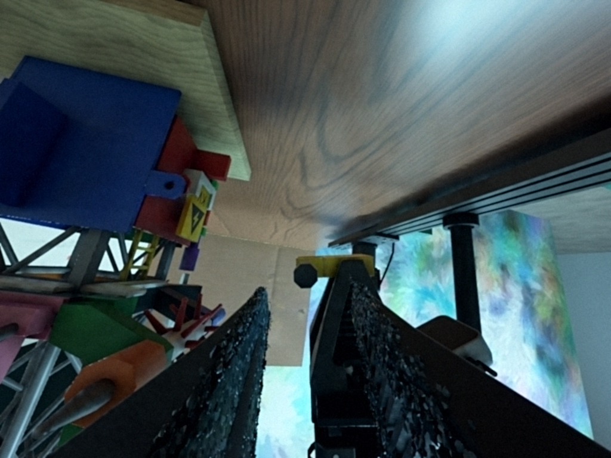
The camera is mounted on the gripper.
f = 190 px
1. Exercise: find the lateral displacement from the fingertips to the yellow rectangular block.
left: 109 mm
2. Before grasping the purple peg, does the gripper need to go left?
yes
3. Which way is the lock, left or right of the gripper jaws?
right
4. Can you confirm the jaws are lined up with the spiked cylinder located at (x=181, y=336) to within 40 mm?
no
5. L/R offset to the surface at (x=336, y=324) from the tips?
right: 18 mm
